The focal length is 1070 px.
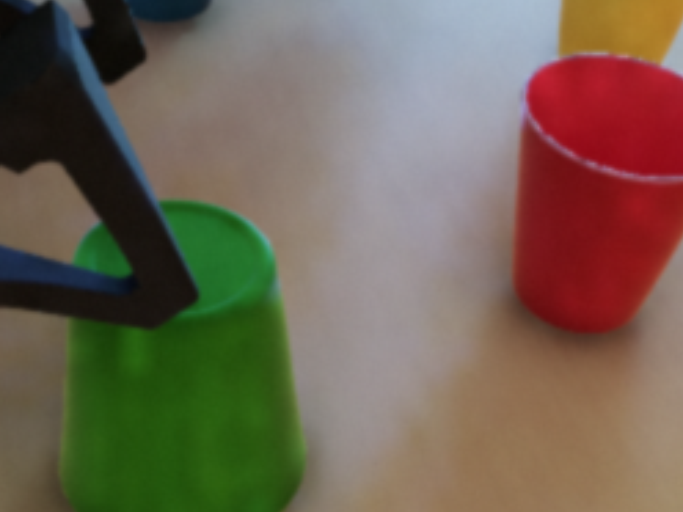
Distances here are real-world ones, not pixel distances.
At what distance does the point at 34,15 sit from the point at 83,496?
172mm

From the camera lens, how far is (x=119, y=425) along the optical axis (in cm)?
29.1

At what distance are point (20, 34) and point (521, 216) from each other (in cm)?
23.2

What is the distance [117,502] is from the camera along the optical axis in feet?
1.011

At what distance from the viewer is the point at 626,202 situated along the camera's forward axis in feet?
1.132

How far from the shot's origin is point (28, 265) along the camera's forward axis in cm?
22.2

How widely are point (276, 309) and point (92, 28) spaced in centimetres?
9.1

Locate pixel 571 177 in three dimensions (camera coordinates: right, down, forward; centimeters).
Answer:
(7.5, -2.6, 34.8)

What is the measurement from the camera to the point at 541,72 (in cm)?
38.2

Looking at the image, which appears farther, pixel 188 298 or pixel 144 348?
pixel 144 348

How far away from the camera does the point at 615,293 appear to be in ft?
1.247

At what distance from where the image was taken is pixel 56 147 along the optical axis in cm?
18.8

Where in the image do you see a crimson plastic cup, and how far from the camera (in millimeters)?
(645, 128), 402 millimeters

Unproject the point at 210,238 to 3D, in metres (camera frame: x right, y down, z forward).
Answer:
(-0.035, -0.004, 0.298)

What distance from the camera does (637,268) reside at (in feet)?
1.218

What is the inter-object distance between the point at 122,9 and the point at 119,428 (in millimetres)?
112

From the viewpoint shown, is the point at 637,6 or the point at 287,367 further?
the point at 637,6

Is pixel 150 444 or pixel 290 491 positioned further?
pixel 290 491
